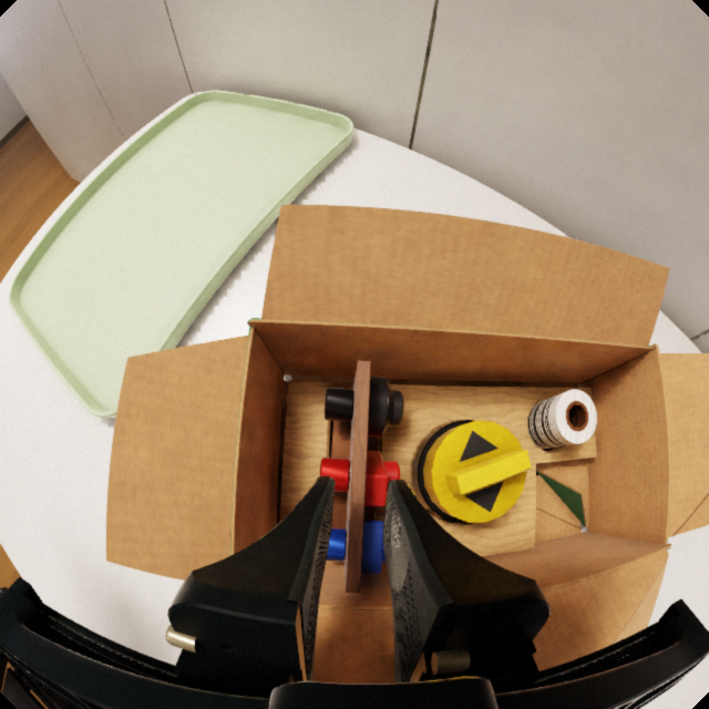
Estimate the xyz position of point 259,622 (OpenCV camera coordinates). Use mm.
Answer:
(-14, 39, 37)

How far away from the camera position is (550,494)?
20.3 cm

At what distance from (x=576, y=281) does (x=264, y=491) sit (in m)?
0.191

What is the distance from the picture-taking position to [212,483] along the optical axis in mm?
118

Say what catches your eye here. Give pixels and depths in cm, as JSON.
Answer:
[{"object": "yellow disc", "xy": [458, 469], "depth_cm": 16.2}, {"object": "green tray", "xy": [236, 155], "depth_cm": 30.4}, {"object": "black plug", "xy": [339, 399], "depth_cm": 17.3}, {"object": "label roll", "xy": [573, 411], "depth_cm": 18.5}]

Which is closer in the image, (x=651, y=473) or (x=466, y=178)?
(x=651, y=473)

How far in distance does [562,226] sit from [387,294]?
0.277 metres

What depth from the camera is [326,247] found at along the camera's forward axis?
0.127 metres

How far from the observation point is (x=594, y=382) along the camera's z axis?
21.1 cm

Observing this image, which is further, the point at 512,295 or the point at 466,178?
the point at 466,178

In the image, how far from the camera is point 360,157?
0.305 metres

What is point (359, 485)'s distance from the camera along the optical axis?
5.38 inches

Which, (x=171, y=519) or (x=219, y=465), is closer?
(x=171, y=519)

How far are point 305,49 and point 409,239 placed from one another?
32.1cm

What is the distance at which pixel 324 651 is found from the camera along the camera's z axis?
91mm

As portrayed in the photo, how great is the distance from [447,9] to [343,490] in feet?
1.165

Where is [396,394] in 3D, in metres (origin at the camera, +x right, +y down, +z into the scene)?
(0.022, 0.021, 0.178)

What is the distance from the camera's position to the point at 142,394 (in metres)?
0.106
